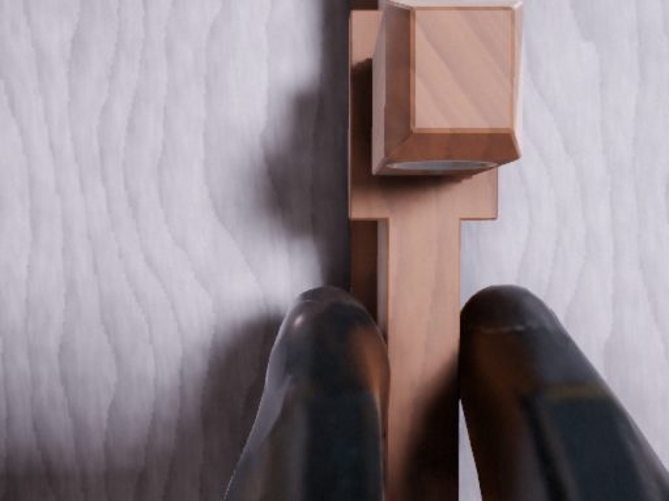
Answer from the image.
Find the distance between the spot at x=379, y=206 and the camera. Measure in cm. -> 9.7 cm
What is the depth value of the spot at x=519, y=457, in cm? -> 7.6 cm
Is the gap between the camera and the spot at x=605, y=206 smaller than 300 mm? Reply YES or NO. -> YES
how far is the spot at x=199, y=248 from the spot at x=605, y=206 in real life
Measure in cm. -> 7.0 cm
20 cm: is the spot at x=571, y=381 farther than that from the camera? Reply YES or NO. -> NO
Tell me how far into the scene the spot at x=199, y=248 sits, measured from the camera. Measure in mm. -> 124 mm
